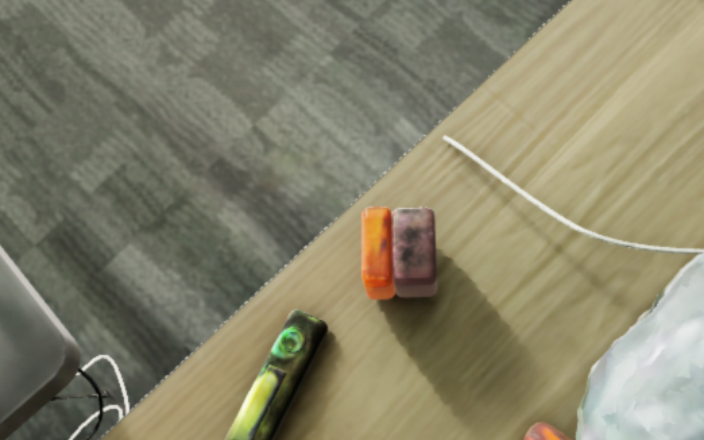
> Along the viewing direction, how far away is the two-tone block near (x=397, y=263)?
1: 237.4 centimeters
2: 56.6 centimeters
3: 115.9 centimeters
2
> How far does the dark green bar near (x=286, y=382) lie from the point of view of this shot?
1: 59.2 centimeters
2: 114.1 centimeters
1
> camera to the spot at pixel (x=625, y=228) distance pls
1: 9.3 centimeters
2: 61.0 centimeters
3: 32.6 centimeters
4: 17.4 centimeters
2
